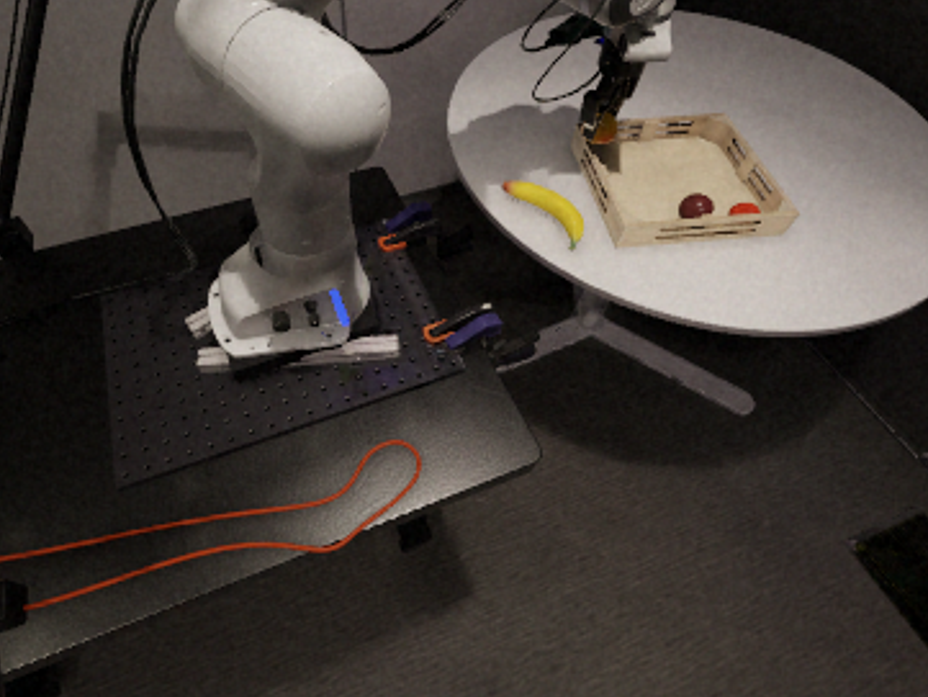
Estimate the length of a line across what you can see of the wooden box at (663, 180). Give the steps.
Actual size ≈ 31.2 cm
Opposite edges: (589, 186), (769, 172)
Apparent size = sqrt((769 - 589)^2 + (186 - 172)^2) = 181 px
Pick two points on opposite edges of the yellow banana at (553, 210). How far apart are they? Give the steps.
Actual size ≈ 15.4 cm
Opposite edges: (519, 180), (582, 236)
Apparent size = sqrt((582 - 519)^2 + (236 - 180)^2) = 84 px
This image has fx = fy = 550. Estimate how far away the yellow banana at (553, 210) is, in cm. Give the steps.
Depth = focal length * actual size / apparent size = 550 * 15.4 / 84 = 100.8 cm
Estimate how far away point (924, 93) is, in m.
1.23
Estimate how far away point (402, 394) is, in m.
0.73
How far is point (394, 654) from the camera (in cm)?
122.7
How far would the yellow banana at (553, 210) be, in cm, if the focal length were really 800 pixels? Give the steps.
Depth = focal length * actual size / apparent size = 800 * 15.4 / 84 = 146.7 cm
